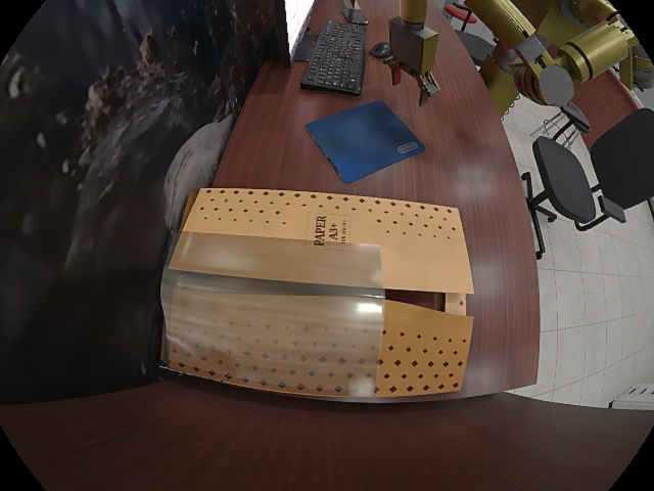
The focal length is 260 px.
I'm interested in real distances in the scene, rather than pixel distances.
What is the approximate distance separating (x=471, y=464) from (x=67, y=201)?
478 mm

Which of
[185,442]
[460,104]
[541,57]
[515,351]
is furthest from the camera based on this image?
[460,104]

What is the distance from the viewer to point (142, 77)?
0.22 meters

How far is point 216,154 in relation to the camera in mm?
512

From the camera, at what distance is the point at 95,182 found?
0.649ft

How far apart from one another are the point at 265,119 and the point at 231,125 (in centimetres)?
10.1

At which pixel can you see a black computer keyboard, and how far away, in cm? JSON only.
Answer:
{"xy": [326, 72], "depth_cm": 56.1}

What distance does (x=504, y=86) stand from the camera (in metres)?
0.65

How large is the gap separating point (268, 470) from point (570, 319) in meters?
1.99

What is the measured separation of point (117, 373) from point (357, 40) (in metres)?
1.00

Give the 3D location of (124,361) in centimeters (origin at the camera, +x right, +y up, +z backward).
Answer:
(-28.3, -16.2, -25.4)

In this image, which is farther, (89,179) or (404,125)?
(404,125)

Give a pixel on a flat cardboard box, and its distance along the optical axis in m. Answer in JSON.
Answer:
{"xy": [416, 285], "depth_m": 0.368}

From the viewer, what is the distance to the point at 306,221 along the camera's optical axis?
0.41 metres

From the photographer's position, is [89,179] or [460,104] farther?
[460,104]

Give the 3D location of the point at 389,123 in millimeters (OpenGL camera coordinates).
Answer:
(145, 282, -535)

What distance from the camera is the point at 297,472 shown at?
0.17 m

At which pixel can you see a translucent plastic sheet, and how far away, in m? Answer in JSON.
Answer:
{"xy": [259, 323], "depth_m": 0.347}

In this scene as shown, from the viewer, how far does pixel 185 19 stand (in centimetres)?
25.3

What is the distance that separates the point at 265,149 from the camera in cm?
50.1
